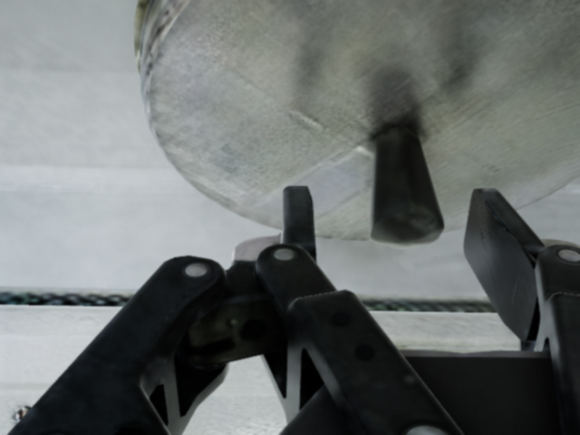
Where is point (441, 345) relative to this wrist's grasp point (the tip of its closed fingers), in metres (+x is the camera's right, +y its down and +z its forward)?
(0.039, 0.058, 0.087)

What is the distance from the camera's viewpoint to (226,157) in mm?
186

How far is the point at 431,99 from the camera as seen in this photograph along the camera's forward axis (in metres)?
0.160

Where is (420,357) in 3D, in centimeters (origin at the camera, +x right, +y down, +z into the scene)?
(2.2, 2.4, 9.7)

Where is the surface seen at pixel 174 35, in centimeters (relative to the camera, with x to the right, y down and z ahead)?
(-2.9, -4.6, 14.7)

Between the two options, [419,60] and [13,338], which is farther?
[13,338]

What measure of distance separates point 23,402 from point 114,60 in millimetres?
167

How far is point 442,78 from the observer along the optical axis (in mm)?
153

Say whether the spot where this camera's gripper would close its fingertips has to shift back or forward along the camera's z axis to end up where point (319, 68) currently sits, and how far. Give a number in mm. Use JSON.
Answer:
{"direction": "back", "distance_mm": 20}

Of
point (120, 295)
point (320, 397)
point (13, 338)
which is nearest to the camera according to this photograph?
point (320, 397)

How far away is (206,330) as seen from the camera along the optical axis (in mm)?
116

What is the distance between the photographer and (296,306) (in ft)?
0.325

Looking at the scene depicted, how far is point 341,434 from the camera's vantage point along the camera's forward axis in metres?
0.082

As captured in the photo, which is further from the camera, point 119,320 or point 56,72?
point 56,72

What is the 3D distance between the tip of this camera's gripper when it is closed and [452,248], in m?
0.185

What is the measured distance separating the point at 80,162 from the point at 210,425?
188 mm

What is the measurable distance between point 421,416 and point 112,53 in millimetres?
259

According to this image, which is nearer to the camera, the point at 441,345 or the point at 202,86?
the point at 202,86

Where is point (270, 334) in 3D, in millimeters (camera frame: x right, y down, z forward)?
(-4, 25, 123)

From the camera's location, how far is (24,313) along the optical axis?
0.266 metres

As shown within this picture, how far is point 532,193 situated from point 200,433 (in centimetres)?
16.8

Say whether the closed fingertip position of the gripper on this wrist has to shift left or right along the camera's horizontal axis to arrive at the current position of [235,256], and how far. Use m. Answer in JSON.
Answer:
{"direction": "left", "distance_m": 0.041}

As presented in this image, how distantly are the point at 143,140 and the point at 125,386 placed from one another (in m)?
0.277

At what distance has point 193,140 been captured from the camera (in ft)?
0.592

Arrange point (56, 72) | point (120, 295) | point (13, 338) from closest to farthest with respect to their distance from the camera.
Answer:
point (13, 338) → point (56, 72) → point (120, 295)

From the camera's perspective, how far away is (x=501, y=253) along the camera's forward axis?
0.142m

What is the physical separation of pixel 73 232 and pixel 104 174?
4.0 cm
